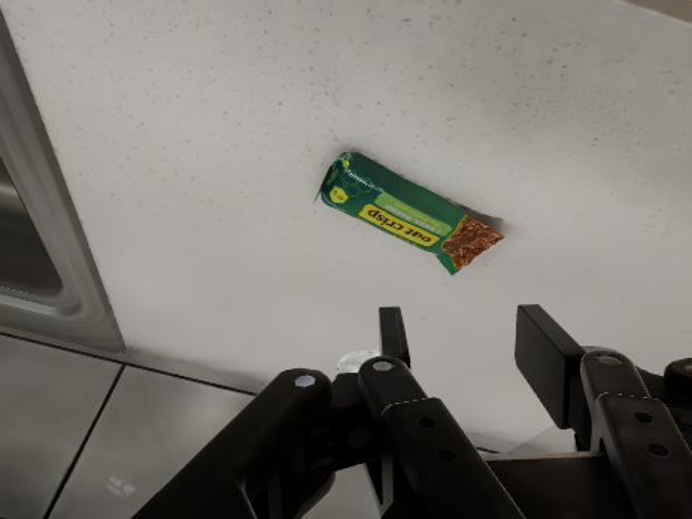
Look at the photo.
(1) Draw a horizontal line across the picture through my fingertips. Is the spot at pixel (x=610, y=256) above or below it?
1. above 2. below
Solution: 1.
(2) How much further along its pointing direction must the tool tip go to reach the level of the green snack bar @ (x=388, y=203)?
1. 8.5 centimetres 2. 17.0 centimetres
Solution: 2.
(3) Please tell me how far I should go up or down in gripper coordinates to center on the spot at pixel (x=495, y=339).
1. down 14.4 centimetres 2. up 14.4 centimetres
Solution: 1.
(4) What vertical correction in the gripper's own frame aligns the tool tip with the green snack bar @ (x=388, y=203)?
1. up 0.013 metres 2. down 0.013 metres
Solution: 1.
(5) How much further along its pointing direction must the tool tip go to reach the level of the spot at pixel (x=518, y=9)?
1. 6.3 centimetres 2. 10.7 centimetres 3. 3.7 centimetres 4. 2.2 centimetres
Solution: 2.
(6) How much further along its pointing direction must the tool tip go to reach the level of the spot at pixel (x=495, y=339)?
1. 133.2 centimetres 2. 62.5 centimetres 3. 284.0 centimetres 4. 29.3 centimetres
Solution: 4.
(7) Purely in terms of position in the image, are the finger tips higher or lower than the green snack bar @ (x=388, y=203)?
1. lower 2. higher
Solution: 1.
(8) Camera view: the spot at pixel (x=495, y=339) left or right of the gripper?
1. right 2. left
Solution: 1.
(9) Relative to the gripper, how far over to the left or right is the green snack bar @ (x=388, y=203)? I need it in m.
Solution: Left 0.015 metres
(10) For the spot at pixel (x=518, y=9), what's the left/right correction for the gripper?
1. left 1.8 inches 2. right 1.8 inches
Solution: 2.
